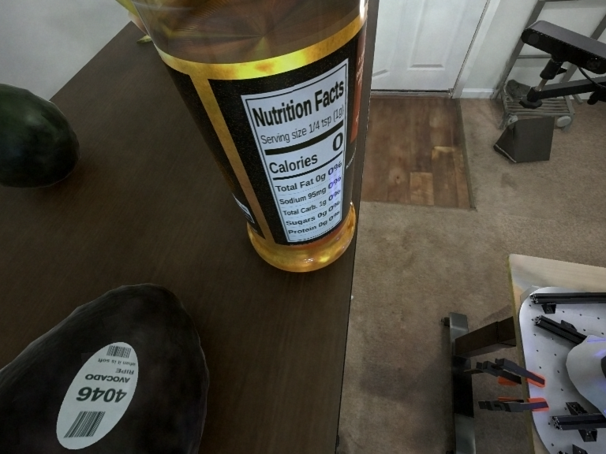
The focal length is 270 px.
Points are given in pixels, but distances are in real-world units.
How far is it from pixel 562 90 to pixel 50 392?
0.93 m

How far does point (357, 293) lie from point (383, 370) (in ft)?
1.31

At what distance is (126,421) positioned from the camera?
6.9 centimetres

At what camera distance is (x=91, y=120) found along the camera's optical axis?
233 millimetres

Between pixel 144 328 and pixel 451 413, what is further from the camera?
pixel 451 413

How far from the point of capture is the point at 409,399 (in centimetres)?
127.7

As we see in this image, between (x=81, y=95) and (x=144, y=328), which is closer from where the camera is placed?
(x=144, y=328)

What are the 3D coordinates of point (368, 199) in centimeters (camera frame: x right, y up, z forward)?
(45.8, 19.1, 192.0)

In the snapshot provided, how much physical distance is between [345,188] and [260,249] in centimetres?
5.3

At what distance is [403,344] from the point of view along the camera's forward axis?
140.2 cm

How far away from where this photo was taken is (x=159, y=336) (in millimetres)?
88

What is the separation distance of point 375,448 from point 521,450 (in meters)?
0.59

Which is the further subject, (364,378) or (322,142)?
(364,378)

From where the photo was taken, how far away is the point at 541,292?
79.8 centimetres

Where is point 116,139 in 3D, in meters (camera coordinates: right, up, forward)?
(-0.150, 0.071, 0.217)

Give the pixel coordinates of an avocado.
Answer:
(32, 154)

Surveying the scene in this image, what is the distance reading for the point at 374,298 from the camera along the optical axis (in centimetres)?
154.3

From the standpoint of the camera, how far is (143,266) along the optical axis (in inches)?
6.12
